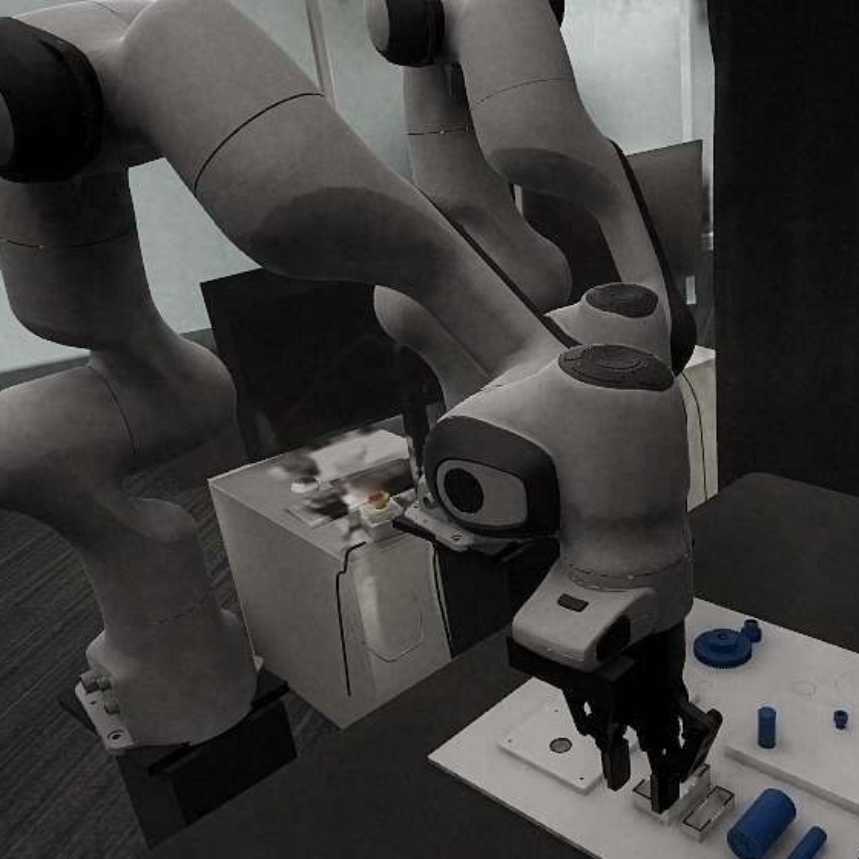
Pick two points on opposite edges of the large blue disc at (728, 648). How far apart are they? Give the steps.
True size ≈ 6.1 cm
Endpoints: (693, 648), (751, 648)
Size in pixels = 751 - 693 = 58 px
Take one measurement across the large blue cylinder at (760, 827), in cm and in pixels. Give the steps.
True size ≈ 6.5 cm
Endpoints: (736, 855), (787, 796)
Size in pixels = sqrt((787 - 736)^2 + (855 - 796)^2) = 78 px
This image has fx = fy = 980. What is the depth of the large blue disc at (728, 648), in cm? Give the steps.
Depth = focal length * true size / size in pixels = 980 * 6.1 / 58 = 103.1 cm
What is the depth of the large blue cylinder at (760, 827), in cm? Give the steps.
Depth = focal length * true size / size in pixels = 980 * 6.5 / 78 = 81.7 cm
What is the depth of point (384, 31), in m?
1.000
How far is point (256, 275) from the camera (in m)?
1.833
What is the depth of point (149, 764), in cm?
97.8
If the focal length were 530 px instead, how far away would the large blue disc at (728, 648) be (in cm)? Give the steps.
Depth = focal length * true size / size in pixels = 530 * 6.1 / 58 = 55.7 cm
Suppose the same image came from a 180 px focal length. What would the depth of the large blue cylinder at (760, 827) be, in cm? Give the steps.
Depth = focal length * true size / size in pixels = 180 * 6.5 / 78 = 15.0 cm
